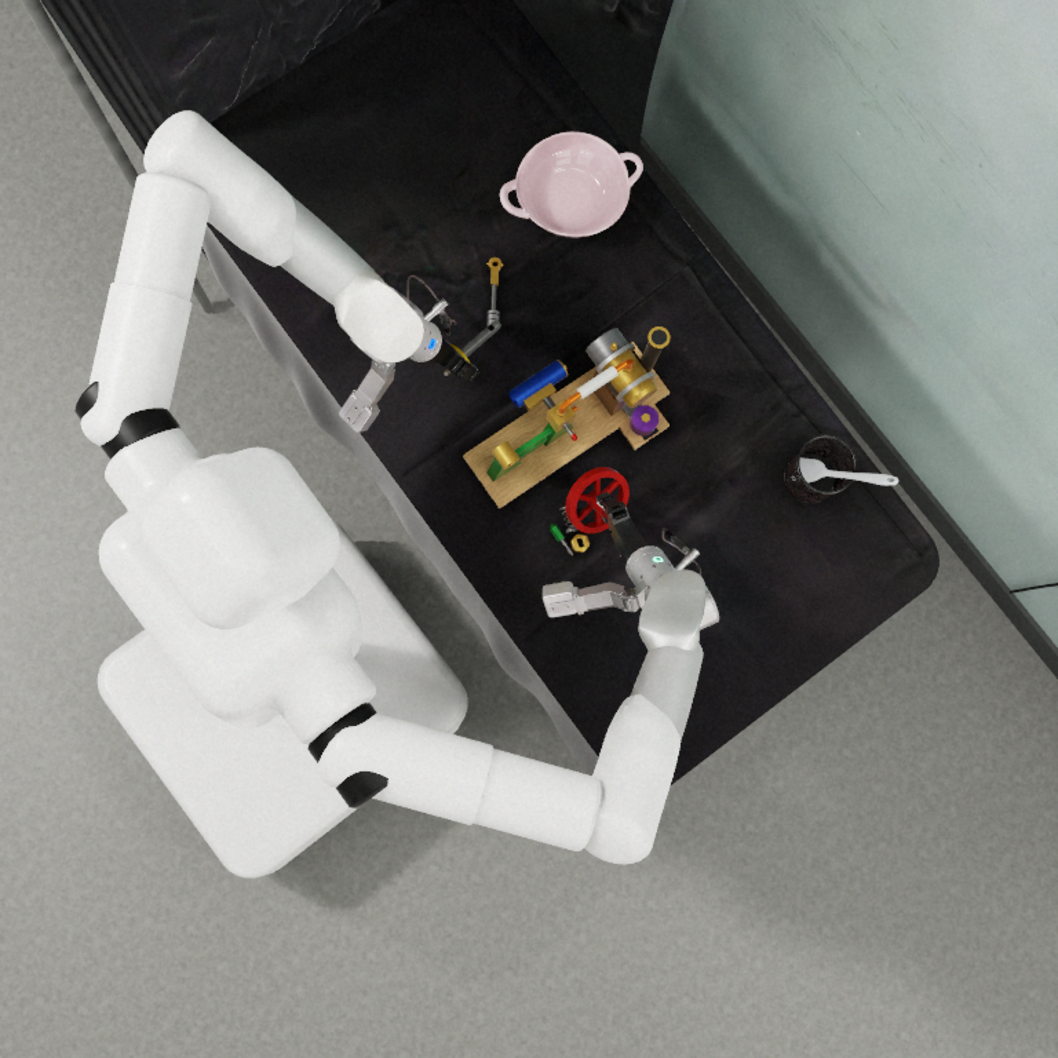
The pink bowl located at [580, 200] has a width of seventeen centimetres.
